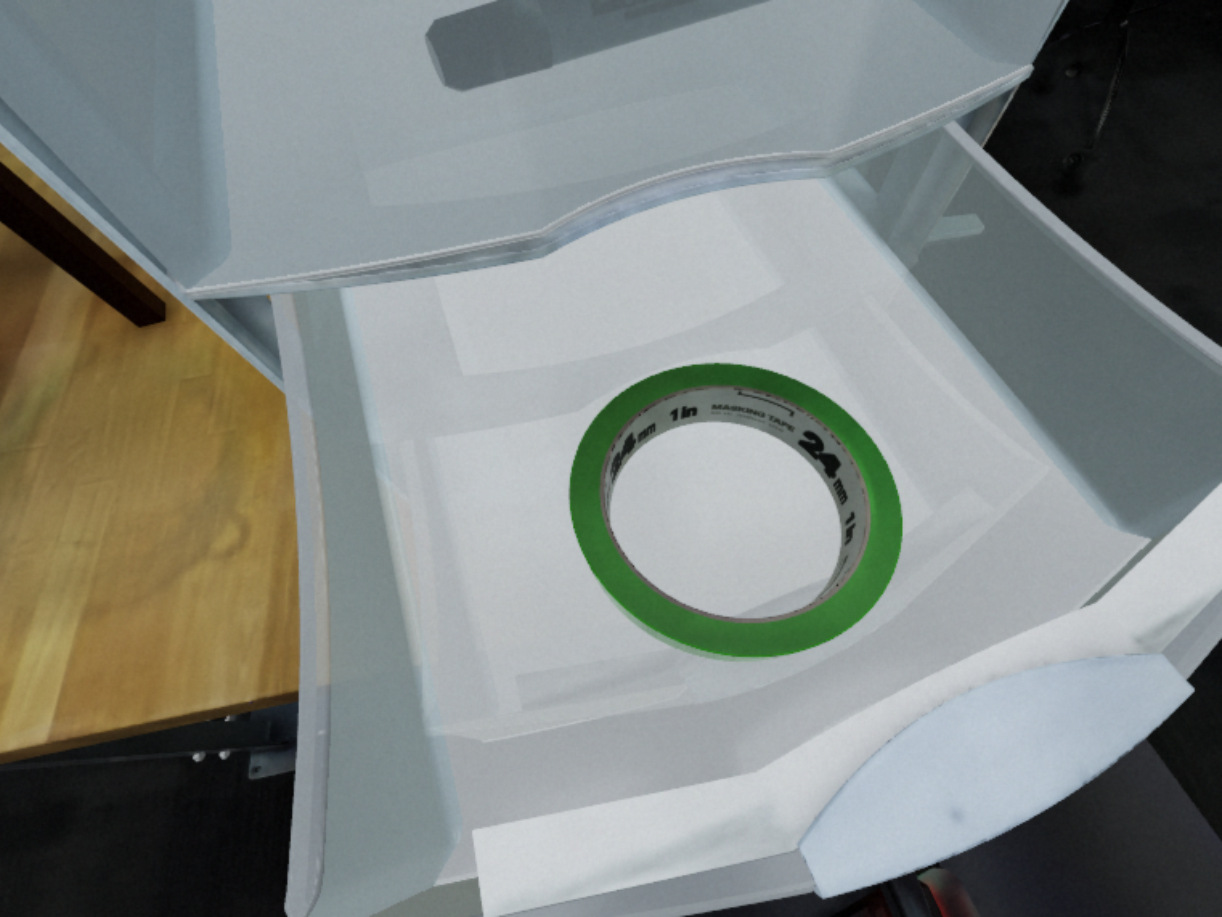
<question>gripper aperture needed for the green tape roll in cm?</question>
<answer>9.8 centimeters</answer>
